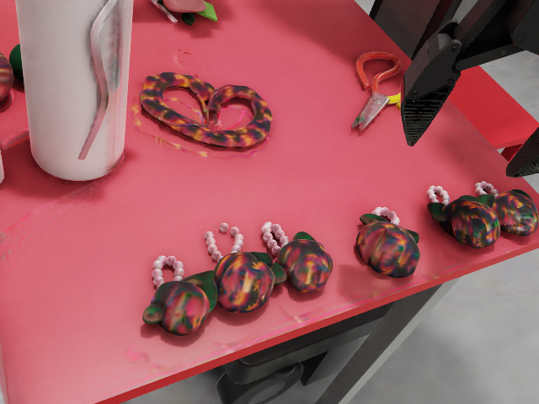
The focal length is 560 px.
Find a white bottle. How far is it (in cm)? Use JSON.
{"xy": [86, 34], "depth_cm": 39.4}
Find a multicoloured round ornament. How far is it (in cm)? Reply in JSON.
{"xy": [170, 301], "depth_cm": 41.5}
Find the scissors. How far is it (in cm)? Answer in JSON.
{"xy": [365, 114], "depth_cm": 66.4}
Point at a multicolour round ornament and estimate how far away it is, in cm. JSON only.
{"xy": [250, 292], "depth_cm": 43.8}
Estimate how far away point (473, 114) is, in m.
1.284
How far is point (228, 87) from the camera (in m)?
0.625
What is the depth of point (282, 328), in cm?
45.8
